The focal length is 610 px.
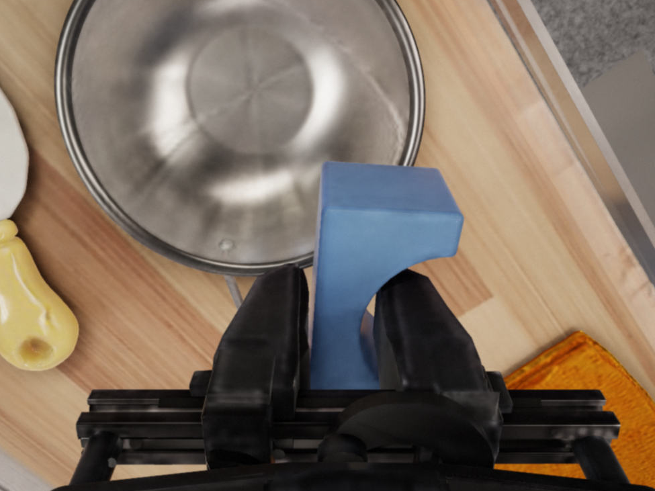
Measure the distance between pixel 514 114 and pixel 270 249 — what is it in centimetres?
8.8

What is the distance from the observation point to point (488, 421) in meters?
0.105

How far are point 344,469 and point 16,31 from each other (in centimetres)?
15.9

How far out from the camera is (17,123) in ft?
0.608

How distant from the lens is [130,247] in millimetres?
211

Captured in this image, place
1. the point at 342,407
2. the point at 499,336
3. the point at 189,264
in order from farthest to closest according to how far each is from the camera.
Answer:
the point at 499,336
the point at 189,264
the point at 342,407

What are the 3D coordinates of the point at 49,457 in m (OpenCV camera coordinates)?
(-0.116, 0.088, 0.254)

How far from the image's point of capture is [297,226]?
191mm

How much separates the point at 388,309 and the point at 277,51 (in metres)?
0.091

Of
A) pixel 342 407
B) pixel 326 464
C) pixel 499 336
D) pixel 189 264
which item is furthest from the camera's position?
pixel 499 336

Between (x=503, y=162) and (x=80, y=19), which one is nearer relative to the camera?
(x=80, y=19)

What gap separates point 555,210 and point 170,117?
13.2 centimetres

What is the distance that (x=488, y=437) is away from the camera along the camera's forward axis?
0.107 m

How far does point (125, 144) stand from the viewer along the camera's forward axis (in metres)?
0.180

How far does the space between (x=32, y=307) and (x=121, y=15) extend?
101mm

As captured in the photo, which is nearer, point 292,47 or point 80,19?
point 80,19

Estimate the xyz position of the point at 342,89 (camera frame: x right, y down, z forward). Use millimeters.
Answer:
(4, -47, 185)

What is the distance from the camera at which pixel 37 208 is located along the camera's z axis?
20.3cm

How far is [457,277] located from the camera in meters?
0.221

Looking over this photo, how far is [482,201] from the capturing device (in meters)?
0.208

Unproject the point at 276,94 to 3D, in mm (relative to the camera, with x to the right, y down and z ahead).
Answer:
(-16, -46, 187)

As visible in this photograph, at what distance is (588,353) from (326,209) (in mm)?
149
